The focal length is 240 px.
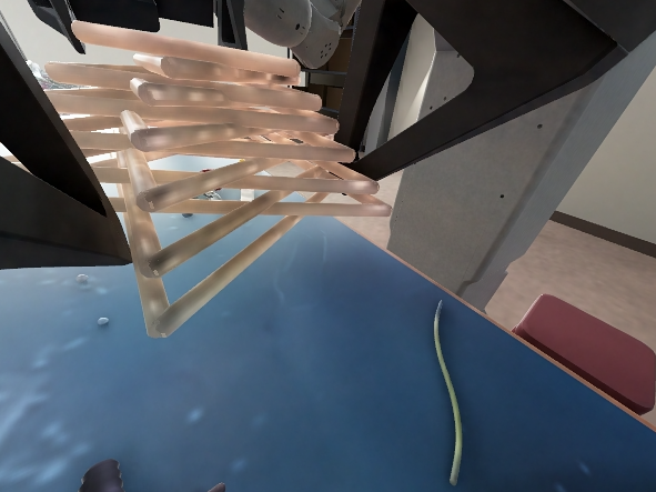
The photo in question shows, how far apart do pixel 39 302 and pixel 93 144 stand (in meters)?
0.205

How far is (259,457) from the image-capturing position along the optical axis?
0.121 m

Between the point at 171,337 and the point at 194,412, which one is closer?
the point at 194,412

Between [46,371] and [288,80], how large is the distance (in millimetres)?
213

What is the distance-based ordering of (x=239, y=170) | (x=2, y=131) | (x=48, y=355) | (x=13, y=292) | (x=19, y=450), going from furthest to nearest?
(x=13, y=292) → (x=48, y=355) → (x=19, y=450) → (x=239, y=170) → (x=2, y=131)

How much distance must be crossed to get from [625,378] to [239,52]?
1.031 meters

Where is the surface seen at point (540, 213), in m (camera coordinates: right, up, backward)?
(0.289, 0.043, -0.321)

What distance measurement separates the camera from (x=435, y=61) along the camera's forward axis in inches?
12.24

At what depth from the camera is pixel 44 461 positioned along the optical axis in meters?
0.113

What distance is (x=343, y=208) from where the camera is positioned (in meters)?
0.080

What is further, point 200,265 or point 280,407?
point 200,265

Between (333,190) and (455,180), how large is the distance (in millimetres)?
311

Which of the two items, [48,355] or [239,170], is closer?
[239,170]

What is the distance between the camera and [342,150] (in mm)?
76

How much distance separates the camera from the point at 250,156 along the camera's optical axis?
0.073 meters

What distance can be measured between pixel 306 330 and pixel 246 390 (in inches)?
2.16

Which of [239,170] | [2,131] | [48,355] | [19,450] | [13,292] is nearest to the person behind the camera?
[2,131]

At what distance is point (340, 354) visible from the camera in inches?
6.64

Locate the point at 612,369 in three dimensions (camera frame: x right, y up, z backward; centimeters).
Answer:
(75.0, -32.6, -62.0)

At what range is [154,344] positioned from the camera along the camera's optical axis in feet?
0.536

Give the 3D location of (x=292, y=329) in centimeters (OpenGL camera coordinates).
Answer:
(-2.7, -6.4, -18.2)

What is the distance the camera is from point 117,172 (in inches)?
2.65

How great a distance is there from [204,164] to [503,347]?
52.6 cm
